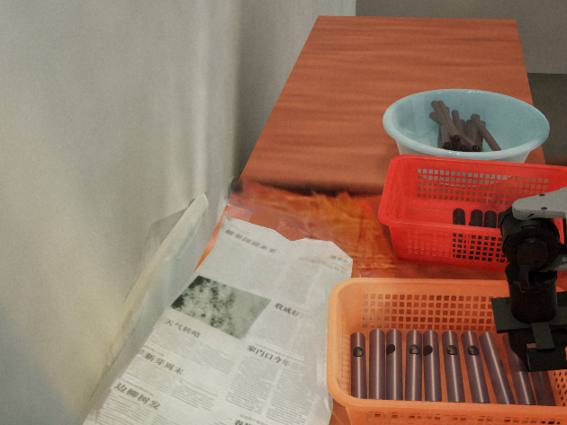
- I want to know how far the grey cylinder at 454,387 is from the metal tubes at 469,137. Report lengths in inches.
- 27.8 inches
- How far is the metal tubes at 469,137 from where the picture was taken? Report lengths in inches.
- 61.4 inches
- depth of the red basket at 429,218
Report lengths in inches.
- 55.3 inches
